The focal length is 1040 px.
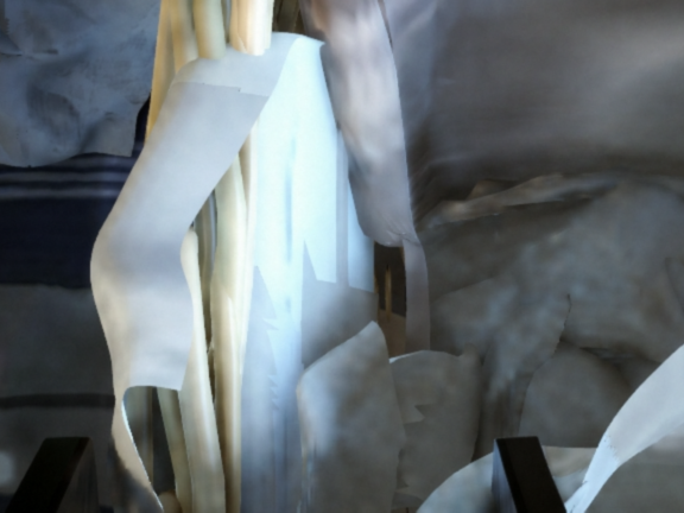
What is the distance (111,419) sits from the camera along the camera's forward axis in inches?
27.04

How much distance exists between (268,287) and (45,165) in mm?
513

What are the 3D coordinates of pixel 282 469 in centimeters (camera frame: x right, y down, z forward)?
(-1.2, 4.4, 21.5)

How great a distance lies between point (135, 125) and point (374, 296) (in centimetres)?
37.6

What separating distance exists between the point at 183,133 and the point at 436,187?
1.088 ft

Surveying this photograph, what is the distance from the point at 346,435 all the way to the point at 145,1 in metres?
0.496

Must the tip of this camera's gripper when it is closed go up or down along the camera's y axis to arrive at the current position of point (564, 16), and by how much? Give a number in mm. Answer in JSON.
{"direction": "up", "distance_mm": 105}

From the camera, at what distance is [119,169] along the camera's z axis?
2.265 feet

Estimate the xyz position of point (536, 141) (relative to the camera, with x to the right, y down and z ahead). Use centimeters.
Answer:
(8.1, -4.8, 43.6)

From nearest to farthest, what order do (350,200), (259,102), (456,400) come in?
(259,102) < (350,200) < (456,400)

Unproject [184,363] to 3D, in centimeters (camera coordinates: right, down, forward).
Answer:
(-2.0, 1.4, 13.4)

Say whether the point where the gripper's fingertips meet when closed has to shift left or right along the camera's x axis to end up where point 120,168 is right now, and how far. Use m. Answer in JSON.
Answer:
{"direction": "left", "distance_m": 0.139}

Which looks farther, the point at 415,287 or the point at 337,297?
the point at 415,287

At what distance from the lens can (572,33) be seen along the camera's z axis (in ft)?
1.027

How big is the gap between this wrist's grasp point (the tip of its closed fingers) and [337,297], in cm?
11.1

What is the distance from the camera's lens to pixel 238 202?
19.9 centimetres

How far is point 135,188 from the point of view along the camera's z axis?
16.4 centimetres

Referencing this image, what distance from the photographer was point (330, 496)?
217mm

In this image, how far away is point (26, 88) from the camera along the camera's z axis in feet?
2.122

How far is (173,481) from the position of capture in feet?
0.653

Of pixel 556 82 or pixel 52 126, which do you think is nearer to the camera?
pixel 556 82

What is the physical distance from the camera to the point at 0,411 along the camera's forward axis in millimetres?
680

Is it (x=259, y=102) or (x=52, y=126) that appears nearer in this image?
(x=259, y=102)

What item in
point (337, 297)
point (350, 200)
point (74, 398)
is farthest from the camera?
point (74, 398)

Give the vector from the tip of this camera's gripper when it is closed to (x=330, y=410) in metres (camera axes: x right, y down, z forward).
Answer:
(0.005, -0.004, 0.034)

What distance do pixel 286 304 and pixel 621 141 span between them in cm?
25.0

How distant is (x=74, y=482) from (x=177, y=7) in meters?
0.095
